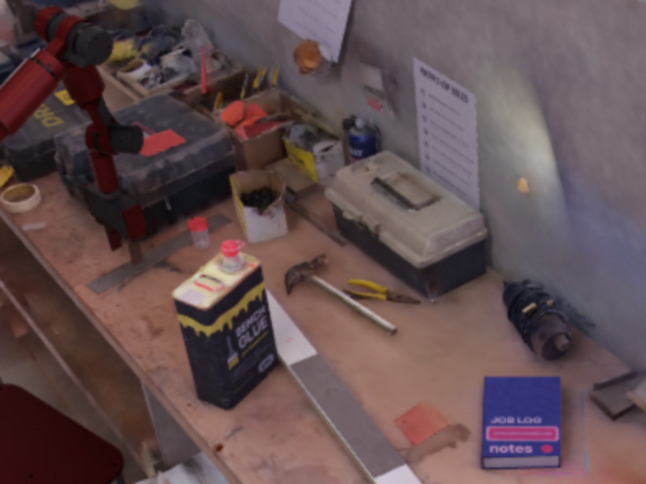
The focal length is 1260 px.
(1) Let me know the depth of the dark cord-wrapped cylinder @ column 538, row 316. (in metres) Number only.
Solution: 2.36
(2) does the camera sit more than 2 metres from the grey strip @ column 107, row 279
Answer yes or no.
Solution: yes
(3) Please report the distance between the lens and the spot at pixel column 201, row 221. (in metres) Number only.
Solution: 2.83
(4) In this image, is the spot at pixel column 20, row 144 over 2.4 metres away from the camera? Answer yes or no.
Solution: yes
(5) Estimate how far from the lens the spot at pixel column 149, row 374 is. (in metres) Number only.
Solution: 2.52
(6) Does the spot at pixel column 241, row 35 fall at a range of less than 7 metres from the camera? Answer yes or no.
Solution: yes
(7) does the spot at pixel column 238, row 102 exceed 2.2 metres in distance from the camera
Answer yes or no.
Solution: yes
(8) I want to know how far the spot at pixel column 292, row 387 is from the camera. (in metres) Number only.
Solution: 2.42
